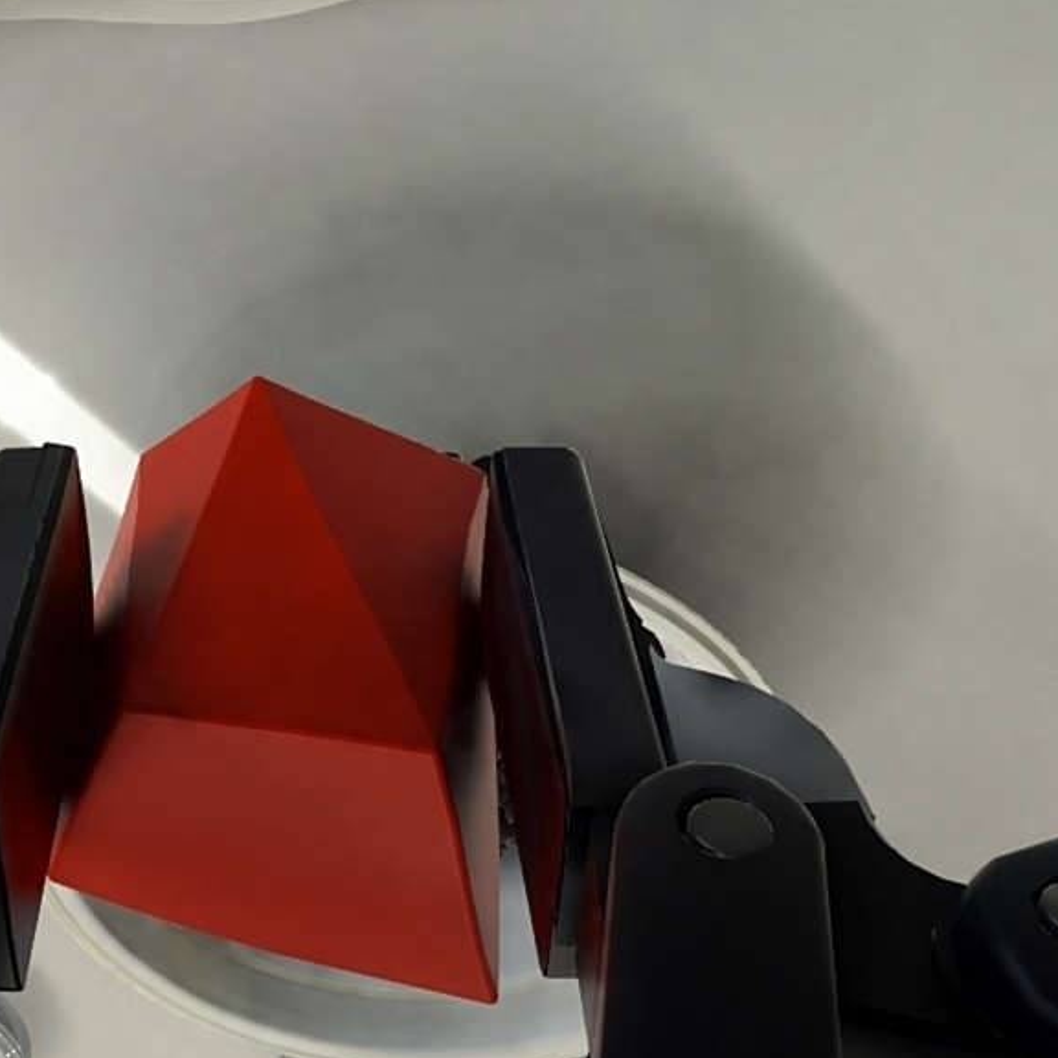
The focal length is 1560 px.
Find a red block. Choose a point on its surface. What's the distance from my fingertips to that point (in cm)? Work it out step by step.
Where the fingertips would meet: pixel (285, 534), depth ≈ 13.4 cm
Red block: pixel (230, 687), depth ≈ 11.4 cm
Ahead = object depth − fingertip depth = 11.4 − 13.4 = -2.0 cm
Right of the fingertips ≈ -0.4 cm
Down from the fingertips ≈ 0.8 cm
Straight-line distance = √(ahead² + right² + down²) = √((-2.0)² + (-0.4)² + 0.8²) = 2.2 cm
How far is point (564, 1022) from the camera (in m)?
0.330
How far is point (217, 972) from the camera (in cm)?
33.9
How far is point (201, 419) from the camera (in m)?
0.145
